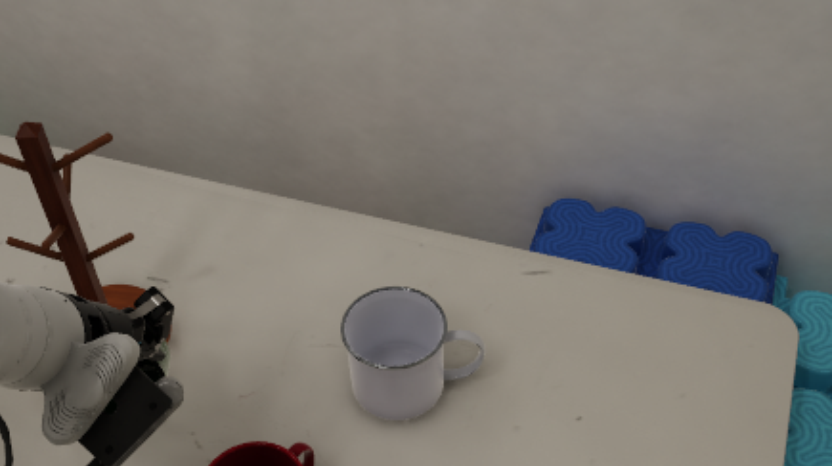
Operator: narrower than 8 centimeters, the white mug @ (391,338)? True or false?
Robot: false
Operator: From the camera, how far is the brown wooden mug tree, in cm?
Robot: 97.4 centimeters
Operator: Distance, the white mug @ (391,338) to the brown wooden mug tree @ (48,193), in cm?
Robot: 39.4 centimeters
